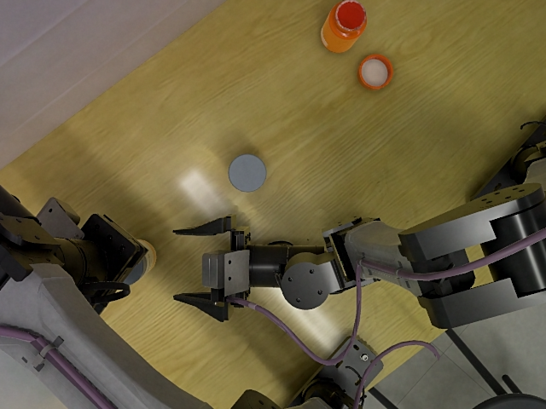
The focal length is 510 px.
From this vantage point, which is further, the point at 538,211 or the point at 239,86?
the point at 239,86

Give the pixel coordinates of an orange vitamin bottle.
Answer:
[339,38]

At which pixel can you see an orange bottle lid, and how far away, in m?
[370,72], 0.760 m

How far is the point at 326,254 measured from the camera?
2.057ft

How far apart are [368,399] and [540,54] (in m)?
1.14

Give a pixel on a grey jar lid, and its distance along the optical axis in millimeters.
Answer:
[251,169], 663 millimeters

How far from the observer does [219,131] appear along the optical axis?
2.475 ft

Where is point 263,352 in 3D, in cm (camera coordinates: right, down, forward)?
(-1.5, 22.5, 77.4)

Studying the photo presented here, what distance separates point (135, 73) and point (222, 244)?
0.28 metres

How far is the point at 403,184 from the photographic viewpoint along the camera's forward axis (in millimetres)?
774

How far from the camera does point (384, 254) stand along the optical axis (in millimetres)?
521

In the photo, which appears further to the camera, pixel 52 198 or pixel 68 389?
pixel 52 198

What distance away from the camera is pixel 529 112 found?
78.0 centimetres

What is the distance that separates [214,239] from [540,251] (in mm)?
462

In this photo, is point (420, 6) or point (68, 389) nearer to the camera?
point (68, 389)

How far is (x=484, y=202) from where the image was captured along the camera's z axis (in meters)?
0.45

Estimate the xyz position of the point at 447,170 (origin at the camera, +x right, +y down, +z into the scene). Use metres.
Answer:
(0.267, -0.051, 0.777)

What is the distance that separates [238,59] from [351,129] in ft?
0.65

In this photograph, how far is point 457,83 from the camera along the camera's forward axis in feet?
2.53

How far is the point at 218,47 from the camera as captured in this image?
0.75 m
